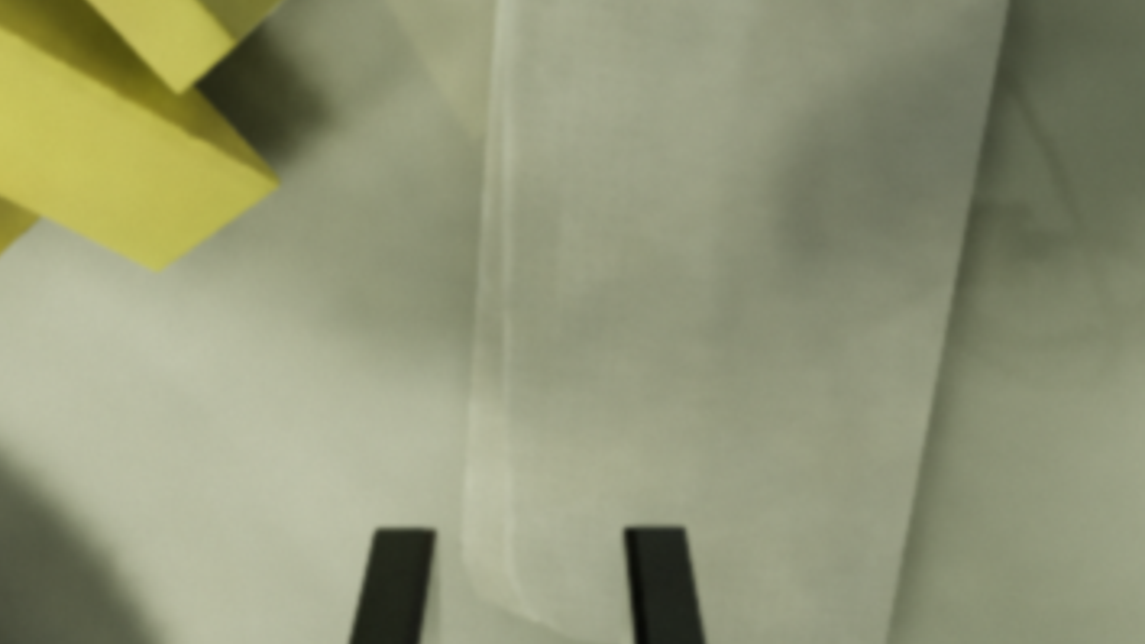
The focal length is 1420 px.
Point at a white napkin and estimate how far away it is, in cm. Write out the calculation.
Location: (687, 211)
Edges: (482, 196), (963, 239)
Span in the image = √((963 - 482)² + (239 - 196)²) = 483 px
True span ≈ 6.5 cm
Distance from the camera = focal length · true span / span in the image = 1420 · 6.5 / 483 = 19.1 cm
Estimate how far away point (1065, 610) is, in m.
0.21
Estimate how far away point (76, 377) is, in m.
0.21
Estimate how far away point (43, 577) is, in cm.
22.6
